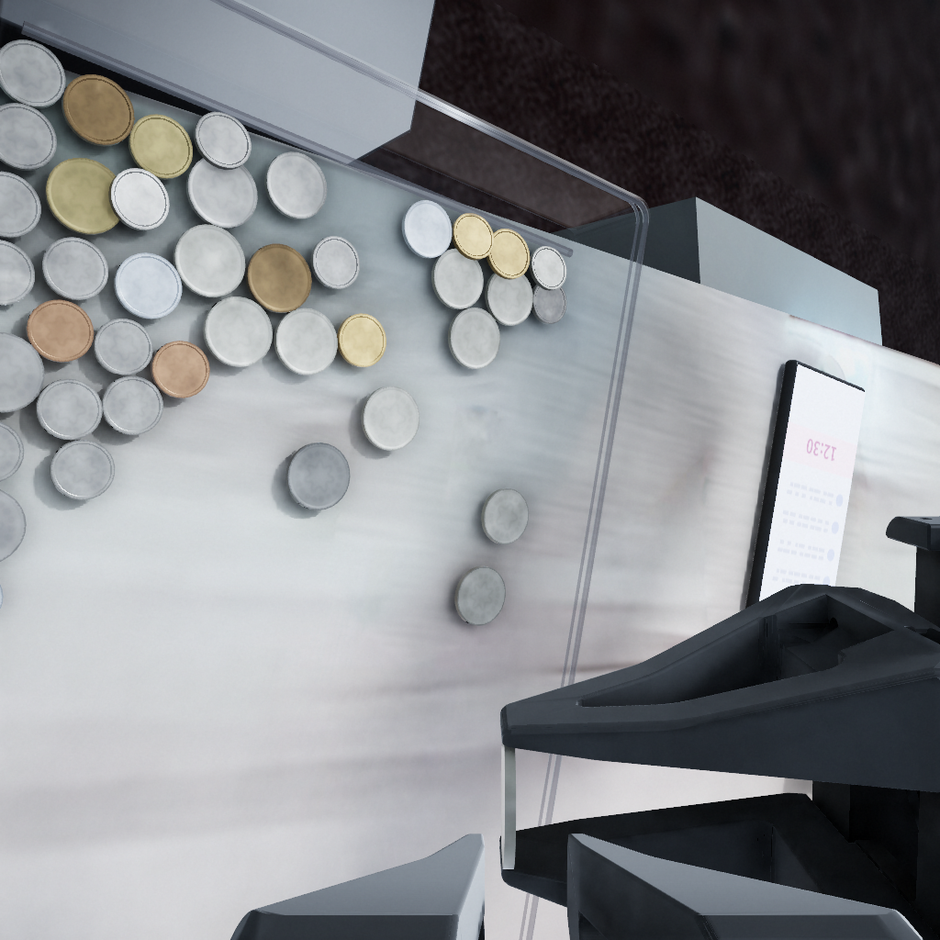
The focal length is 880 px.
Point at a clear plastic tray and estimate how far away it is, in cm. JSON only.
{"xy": [188, 684], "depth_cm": 30.1}
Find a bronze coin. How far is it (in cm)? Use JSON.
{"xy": [92, 96], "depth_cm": 27.1}
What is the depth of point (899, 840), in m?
0.186
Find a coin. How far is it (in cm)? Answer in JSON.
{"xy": [302, 335], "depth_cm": 31.5}
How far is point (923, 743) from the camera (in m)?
0.137
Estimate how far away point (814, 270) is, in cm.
67.6
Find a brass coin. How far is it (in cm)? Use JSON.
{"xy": [83, 193], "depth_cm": 27.1}
